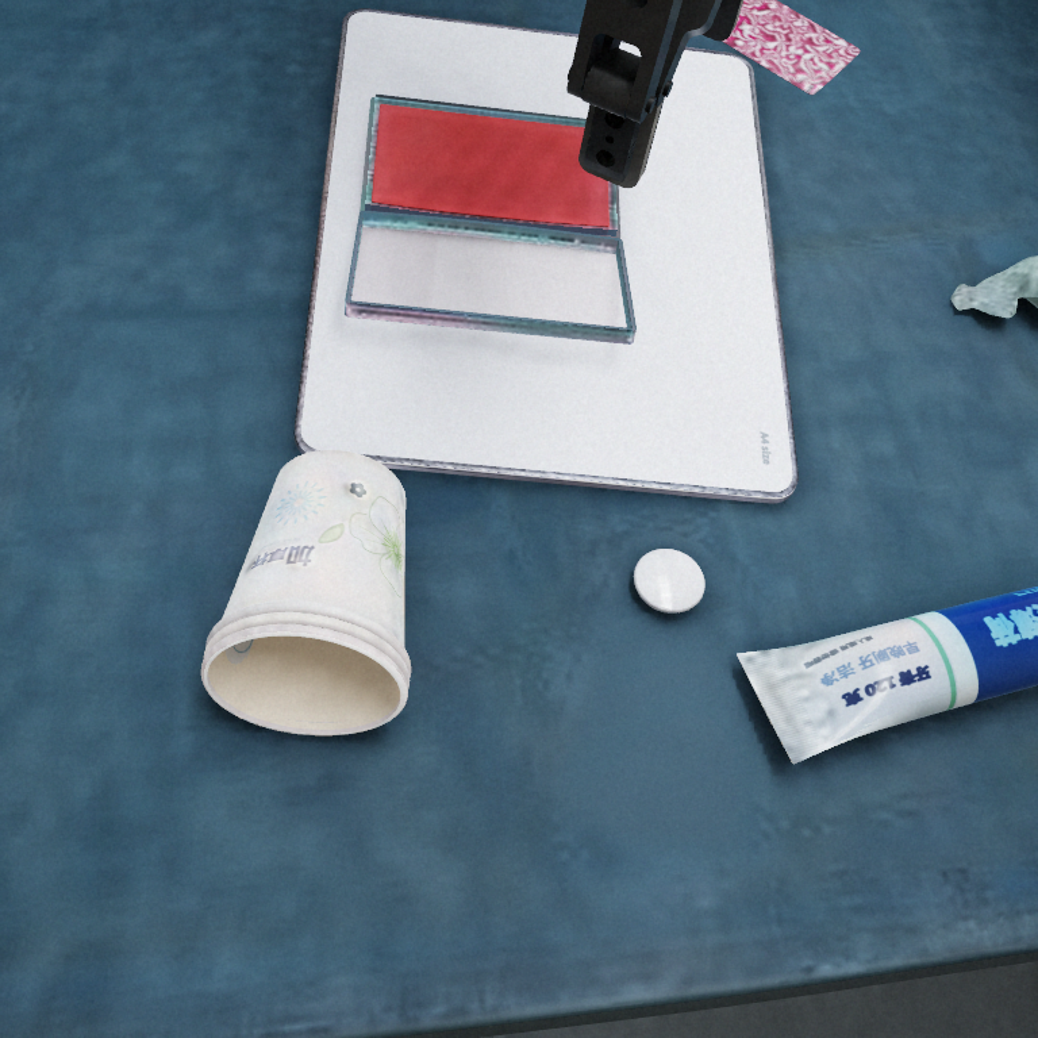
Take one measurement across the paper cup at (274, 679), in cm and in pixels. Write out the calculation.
Actual size ≈ 7.2 cm
Edges: (201, 679), (405, 679)
Apparent size = 405 - 201 = 204 px
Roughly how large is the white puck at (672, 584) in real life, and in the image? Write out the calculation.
Actual size ≈ 3.0 cm
Edges: (643, 555), (694, 606)
Apparent size = √((694 - 643)² + (606 - 555)²) = 72 px
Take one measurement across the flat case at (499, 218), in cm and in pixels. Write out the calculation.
Actual size ≈ 12.4 cm
Edges: (361, 205), (620, 230)
Apparent size = √((620 - 361)² + (230 - 205)²) = 260 px
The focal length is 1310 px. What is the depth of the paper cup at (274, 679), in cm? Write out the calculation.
Depth = focal length × actual size / apparent size = 1310 × 7.2 / 204 = 46.2 cm
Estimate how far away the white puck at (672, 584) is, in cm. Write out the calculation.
Depth = focal length × actual size / apparent size = 1310 × 3.0 / 72 = 54.6 cm
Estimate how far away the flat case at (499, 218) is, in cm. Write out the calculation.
Depth = focal length × actual size / apparent size = 1310 × 12.4 / 260 = 62.5 cm
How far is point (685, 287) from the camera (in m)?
0.628
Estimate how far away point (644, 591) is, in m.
0.532
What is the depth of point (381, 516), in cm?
48.5
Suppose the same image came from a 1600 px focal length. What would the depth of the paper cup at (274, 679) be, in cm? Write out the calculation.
Depth = focal length × actual size / apparent size = 1600 × 7.2 / 204 = 56.5 cm
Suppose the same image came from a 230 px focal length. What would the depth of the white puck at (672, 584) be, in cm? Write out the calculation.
Depth = focal length × actual size / apparent size = 230 × 3.0 / 72 = 9.6 cm
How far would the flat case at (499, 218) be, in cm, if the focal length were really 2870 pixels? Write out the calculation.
Depth = focal length × actual size / apparent size = 2870 × 12.4 / 260 = 136.9 cm
